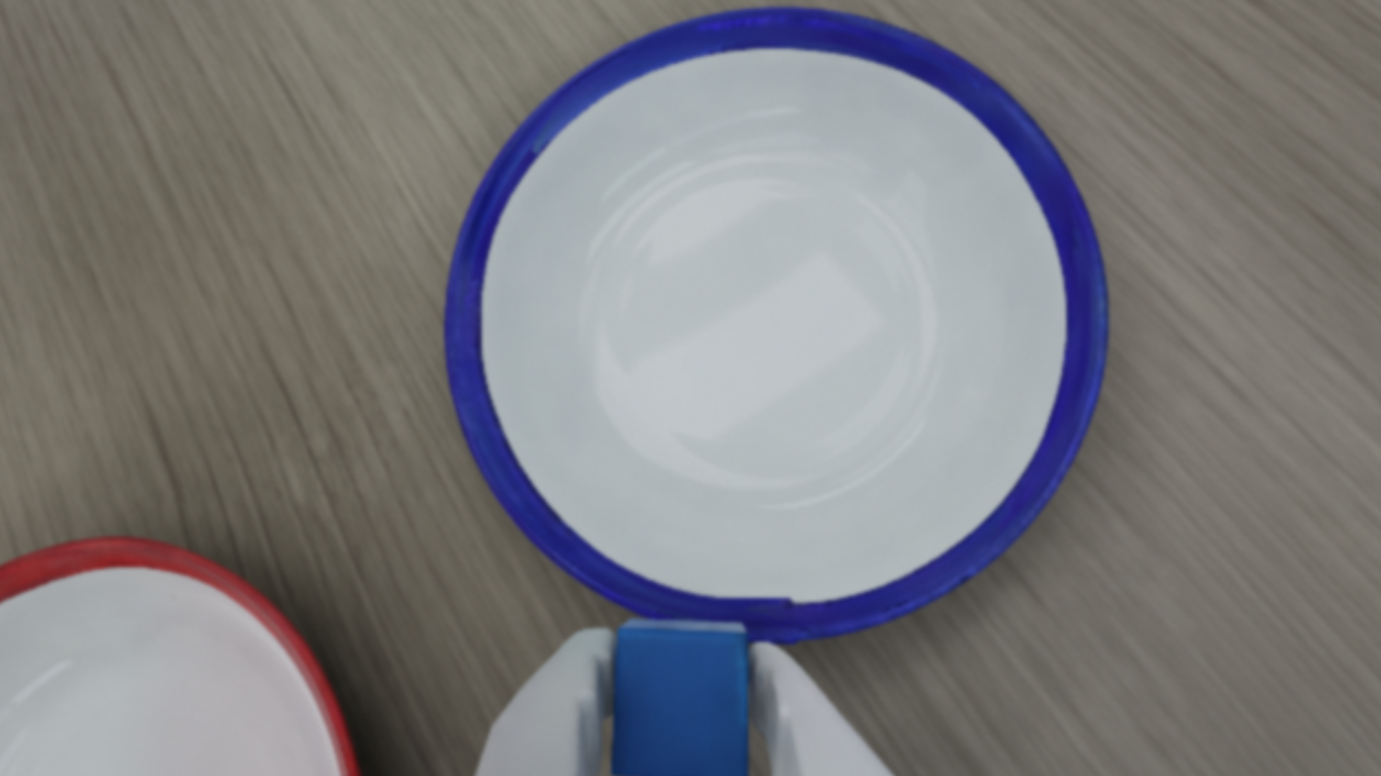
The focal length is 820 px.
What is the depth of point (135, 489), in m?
0.226
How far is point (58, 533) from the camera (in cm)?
22.6
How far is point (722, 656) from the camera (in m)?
0.120
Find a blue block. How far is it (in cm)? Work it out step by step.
Location: (685, 713)
Edges: (613, 697), (747, 703)
Size in the image = sqrt((747 - 613)^2 + (703 - 697)^2) = 134 px
True size: about 1.9 cm
Depth = focal length * true size / size in the image = 820 * 1.9 / 134 = 11.6 cm
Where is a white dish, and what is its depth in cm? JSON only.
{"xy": [843, 227], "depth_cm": 20.5}
